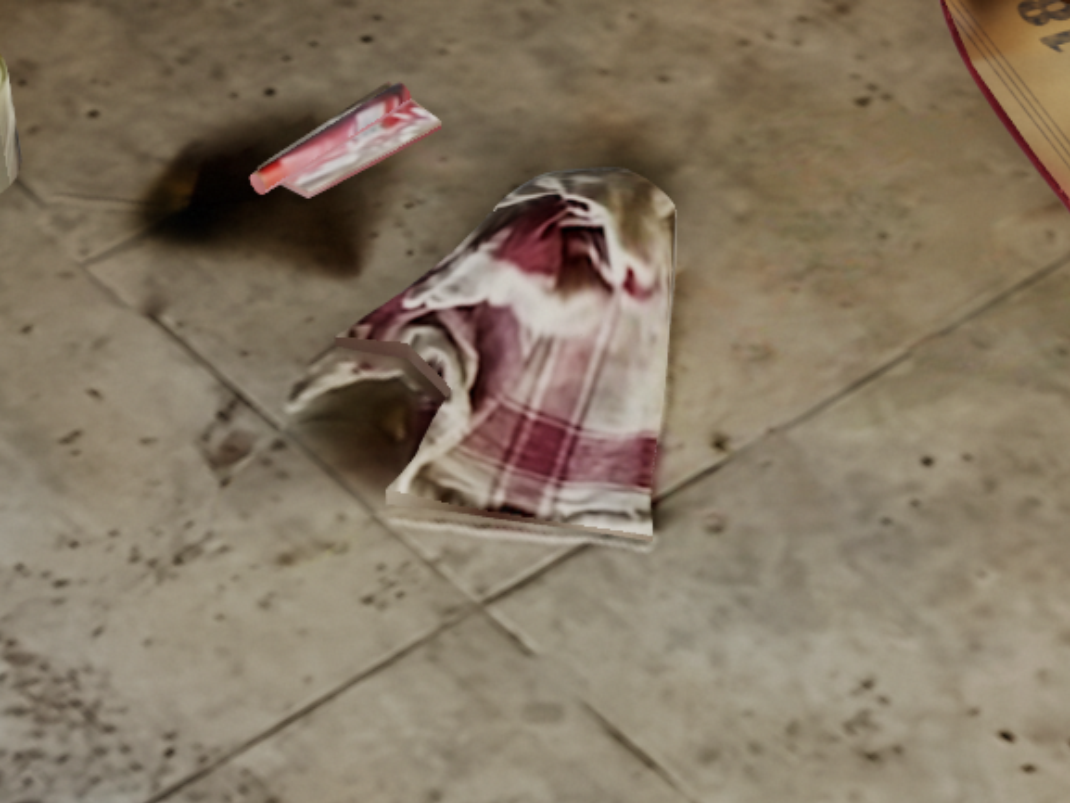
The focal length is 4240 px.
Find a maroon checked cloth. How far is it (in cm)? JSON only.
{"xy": [573, 312], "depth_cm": 244.1}
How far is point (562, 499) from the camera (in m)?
2.365
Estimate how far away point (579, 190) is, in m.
2.486
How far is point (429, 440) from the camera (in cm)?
239.0
